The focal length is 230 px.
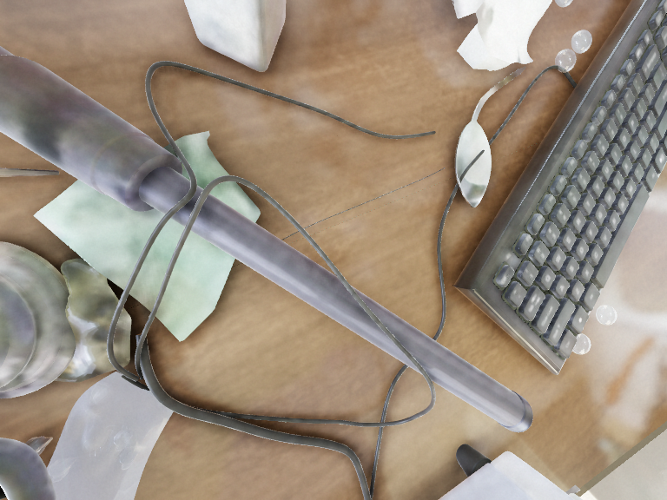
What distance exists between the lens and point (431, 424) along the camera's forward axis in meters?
0.178

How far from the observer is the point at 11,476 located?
0.071 meters

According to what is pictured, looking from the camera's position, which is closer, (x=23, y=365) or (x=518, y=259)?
(x=23, y=365)

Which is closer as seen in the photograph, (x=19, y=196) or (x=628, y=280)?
(x=19, y=196)

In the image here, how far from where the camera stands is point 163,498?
0.441 ft

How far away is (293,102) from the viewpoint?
15.2 cm

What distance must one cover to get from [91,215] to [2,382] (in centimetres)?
8.1

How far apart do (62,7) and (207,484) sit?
0.280 meters

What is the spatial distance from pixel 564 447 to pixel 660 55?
0.378 metres

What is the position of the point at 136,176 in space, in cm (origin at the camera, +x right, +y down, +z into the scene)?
(-7.7, -2.9, 9.2)

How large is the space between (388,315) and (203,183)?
0.120 metres

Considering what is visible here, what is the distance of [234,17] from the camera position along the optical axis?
11.5 centimetres

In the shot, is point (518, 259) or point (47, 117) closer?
point (47, 117)

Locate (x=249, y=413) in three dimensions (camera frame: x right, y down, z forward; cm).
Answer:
(-5.3, 10.3, 14.6)

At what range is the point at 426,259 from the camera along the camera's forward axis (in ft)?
0.586

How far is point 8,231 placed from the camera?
4.66 inches

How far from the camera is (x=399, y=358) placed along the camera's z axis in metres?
0.117
